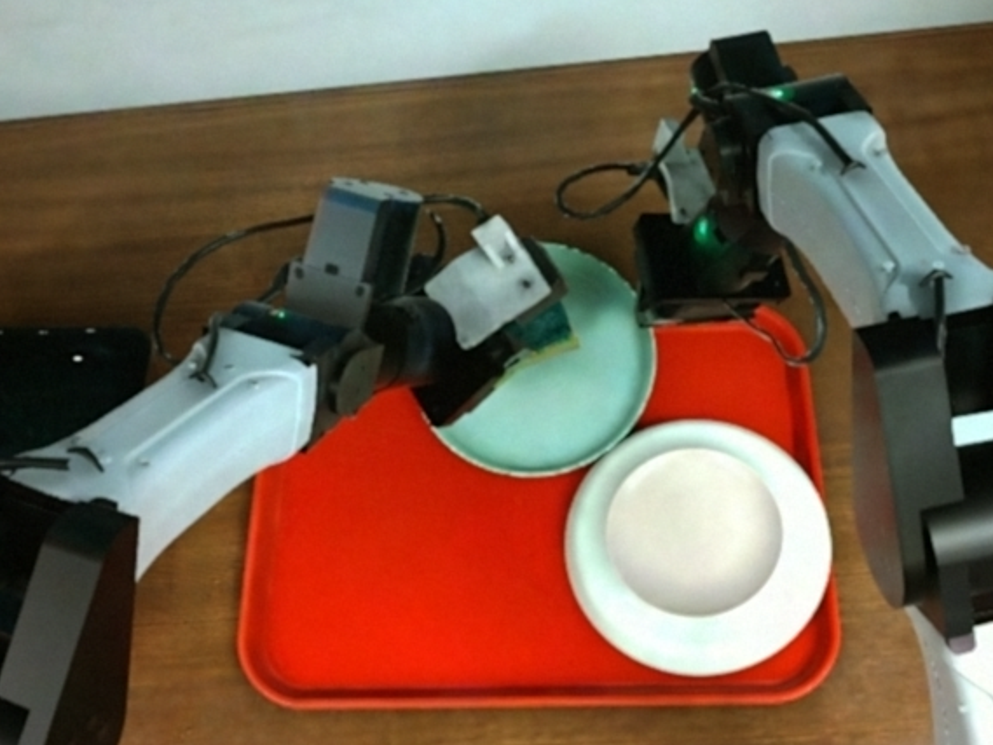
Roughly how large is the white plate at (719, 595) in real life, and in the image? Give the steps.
Physical size ≈ 18.1 cm
Edges: (565, 547), (830, 547)
Apparent size = 830 - 565 = 265 px
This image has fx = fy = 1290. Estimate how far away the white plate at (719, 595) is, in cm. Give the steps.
Distance from the camera = focal length · physical size / apparent size = 1290 · 18.1 / 265 = 88.1 cm
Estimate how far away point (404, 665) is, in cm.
88.3
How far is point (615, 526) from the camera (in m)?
0.899
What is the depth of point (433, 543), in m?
0.928
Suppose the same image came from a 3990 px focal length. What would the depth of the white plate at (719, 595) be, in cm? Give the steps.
Distance from the camera = focal length · physical size / apparent size = 3990 · 18.1 / 265 = 272.5 cm
